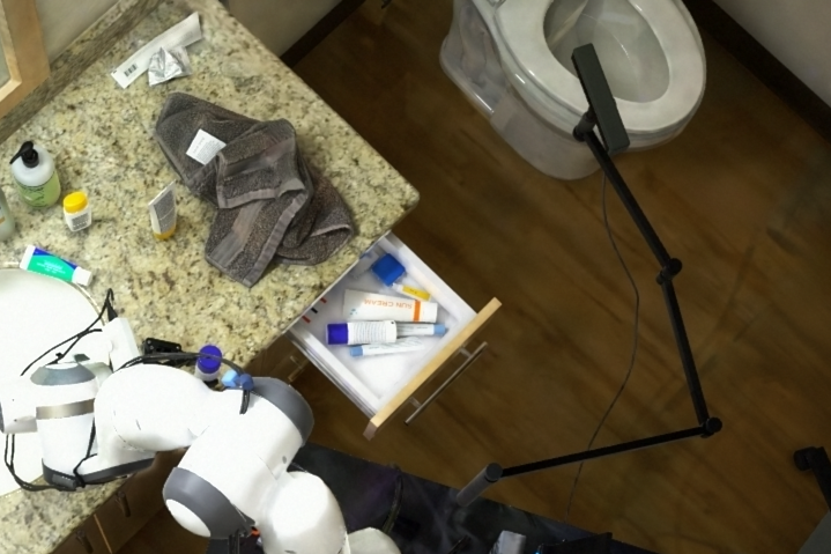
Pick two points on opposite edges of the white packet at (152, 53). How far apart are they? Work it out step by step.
Physical size ≈ 17.2 cm
Edge pixels: (115, 78), (199, 24)
Apparent size = √((199 − 115)² + (78 − 24)²) = 100 px
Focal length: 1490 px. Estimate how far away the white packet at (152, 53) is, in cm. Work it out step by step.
Distance = focal length × physical size / apparent size = 1490 × 17.2 / 100 = 256.3 cm
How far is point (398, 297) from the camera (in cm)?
258.1
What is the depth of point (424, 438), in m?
3.283
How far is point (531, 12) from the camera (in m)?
3.050
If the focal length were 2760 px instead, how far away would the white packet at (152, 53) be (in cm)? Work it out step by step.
Distance = focal length × physical size / apparent size = 2760 × 17.2 / 100 = 474.7 cm
